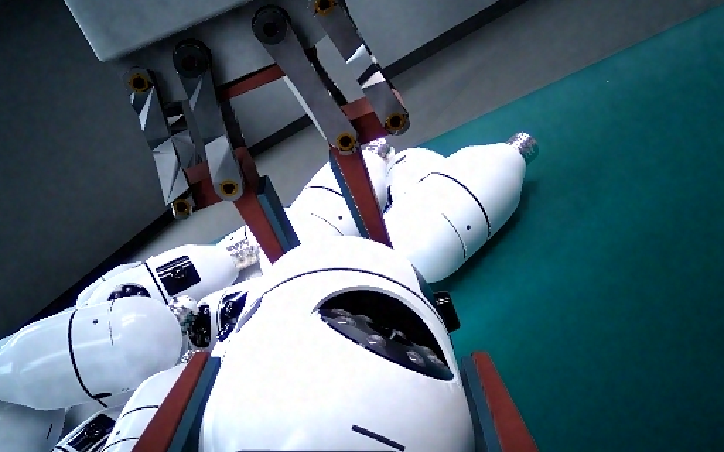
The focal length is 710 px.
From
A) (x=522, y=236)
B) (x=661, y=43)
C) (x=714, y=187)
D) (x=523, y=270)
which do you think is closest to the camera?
(x=714, y=187)

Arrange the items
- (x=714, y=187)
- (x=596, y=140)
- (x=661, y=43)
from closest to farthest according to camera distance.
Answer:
(x=714, y=187) < (x=596, y=140) < (x=661, y=43)

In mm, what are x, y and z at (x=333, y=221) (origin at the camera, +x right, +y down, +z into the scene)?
(-22, -4, 544)

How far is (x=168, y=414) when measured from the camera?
0.16 meters

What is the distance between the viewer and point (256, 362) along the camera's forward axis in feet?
0.51

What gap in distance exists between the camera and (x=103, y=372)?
47.8 centimetres

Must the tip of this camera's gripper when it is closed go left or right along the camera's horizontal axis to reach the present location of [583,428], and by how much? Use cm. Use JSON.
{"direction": "right", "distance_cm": 9.7}

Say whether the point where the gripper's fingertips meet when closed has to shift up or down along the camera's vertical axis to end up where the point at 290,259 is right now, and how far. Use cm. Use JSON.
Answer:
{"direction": "up", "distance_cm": 3.2}

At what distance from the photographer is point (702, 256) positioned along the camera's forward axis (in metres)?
0.35

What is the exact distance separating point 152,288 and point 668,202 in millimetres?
404

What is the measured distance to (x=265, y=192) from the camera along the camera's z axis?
258mm

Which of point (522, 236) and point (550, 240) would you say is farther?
point (522, 236)

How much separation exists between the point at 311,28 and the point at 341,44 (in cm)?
1.1

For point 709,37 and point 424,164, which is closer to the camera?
point 424,164

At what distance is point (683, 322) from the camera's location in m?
0.31

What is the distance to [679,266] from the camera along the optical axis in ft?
1.16

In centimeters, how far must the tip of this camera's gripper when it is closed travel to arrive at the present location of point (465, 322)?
24.3

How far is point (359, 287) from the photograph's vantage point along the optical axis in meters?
0.18

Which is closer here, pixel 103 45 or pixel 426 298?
pixel 426 298

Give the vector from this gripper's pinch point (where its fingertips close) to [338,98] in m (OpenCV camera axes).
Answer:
(-0.003, -0.090, 0.062)

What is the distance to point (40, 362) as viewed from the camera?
475mm

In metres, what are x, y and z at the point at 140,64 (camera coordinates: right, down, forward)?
(-0.072, -0.053, 0.233)

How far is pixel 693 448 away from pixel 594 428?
0.146 feet

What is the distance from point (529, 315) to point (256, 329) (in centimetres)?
25.6

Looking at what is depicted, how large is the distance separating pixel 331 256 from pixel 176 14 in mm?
89

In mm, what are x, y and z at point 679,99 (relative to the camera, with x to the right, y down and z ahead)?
(240, -96, 540)

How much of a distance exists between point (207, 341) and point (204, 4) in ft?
1.31
